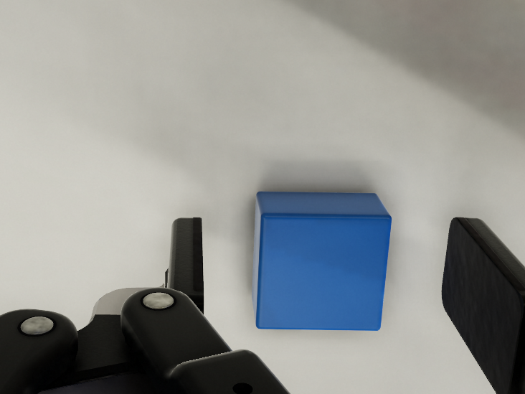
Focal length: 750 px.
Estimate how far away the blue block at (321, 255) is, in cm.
17.4
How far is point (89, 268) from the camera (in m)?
0.186
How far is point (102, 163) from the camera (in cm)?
17.8
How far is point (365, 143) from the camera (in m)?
0.176
